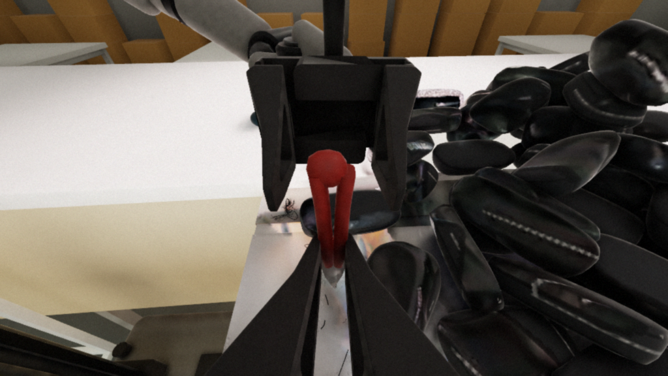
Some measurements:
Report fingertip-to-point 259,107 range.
Distance is 7.6 centimeters.

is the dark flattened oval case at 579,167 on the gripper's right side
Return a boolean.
true

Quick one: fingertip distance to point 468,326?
Distance is 20.1 centimeters.

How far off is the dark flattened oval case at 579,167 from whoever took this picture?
About 24.3 centimeters from the camera.

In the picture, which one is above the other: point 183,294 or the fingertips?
The fingertips appear above point 183,294 in the picture.

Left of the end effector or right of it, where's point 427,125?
Right.

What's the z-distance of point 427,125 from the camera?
The camera is 45.3 centimeters from point 427,125.

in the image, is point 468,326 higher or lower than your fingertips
Point 468,326 is lower in the image.

